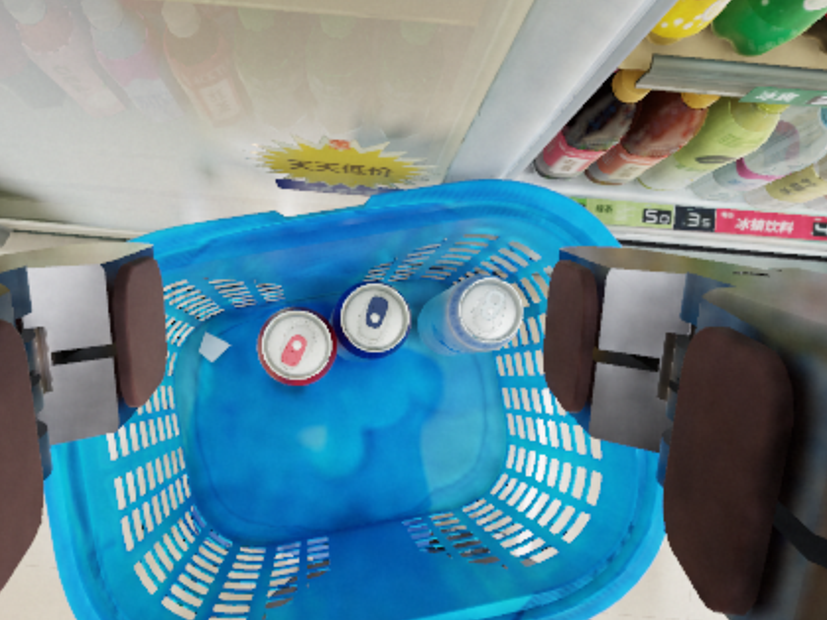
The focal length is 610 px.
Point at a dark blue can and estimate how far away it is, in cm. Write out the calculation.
Position in the image: (386, 323)
Edge pixels: (361, 281), (380, 357)
Span in pixels = sqrt((380 - 361)^2 + (357 - 281)^2) = 78 px
Physical span: about 6.3 cm
Distance from the camera = focal length * physical span / span in pixels = 610 * 6.3 / 78 = 49.3 cm
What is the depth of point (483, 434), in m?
0.655
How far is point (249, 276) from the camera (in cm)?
48.2
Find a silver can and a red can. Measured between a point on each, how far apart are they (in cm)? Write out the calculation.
Silver can: at (493, 304), depth: about 49.9 cm
Red can: at (310, 353), depth: about 48.3 cm
Gap across the image: about 15.5 cm
Depth gap = 49.9 - 48.3 = 1.6 cm
Distance = sqrt(gap across the image^2 + depth gap^2) = sqrt(15.5^2 + 1.6^2) = 15.6 cm
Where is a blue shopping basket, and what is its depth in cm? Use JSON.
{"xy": [359, 467], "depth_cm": 64.5}
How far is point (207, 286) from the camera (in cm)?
49.1
